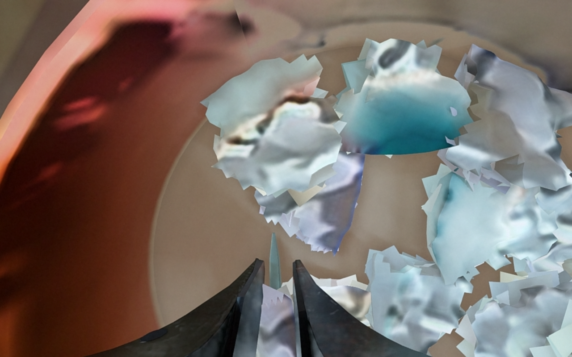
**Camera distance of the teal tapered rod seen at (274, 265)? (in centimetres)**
Roughly 12.0 centimetres

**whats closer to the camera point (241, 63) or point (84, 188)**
Point (84, 188)

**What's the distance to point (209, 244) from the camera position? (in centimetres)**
Roughly 12.7 centimetres

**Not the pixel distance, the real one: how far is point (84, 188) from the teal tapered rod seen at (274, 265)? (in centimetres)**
Roughly 9.3 centimetres

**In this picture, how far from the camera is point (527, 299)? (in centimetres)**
Roughly 10.4 centimetres

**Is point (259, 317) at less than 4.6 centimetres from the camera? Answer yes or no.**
No

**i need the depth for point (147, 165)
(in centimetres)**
Roughly 9.4 centimetres

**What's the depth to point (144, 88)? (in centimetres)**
Roughly 6.4 centimetres

